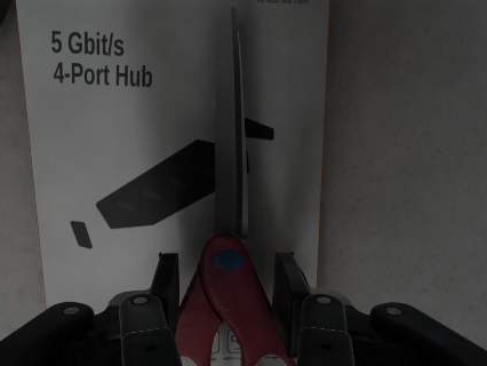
Relative to my fingers, the surface at (x=106, y=191) is on my left.
On the wrist cam picture, the surface at (x=298, y=141) is away from where the fingers aim, vertically, by 5.3 cm up.
Only counting the approach direction, the surface at (x=298, y=141) is forward of the fingertip plane by 1.9 cm.
The axial distance from the jaws to the surface at (x=106, y=191) is 2.0 cm.
